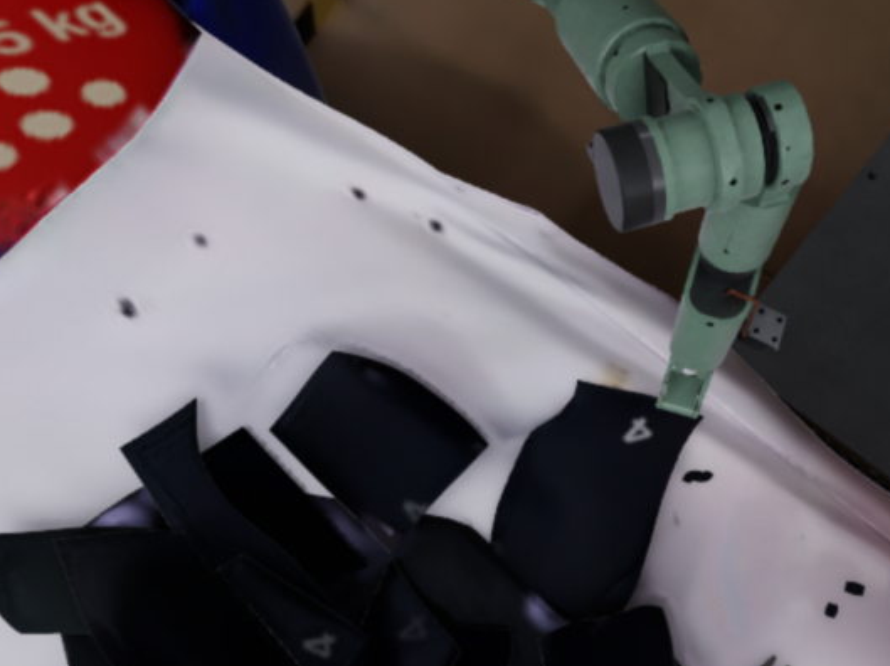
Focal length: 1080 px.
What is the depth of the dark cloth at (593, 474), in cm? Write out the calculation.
Actual size ≈ 21.0 cm
Endpoints: (544, 601), (627, 390)
Apparent size = √((627 − 544)² + (601 − 390)²) = 227 px
Distance = focal length × actual size / apparent size = 1080 × 21.0 / 227 = 99.9 cm
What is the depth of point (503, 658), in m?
0.960
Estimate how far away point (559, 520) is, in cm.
99.4
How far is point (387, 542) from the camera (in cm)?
98.9
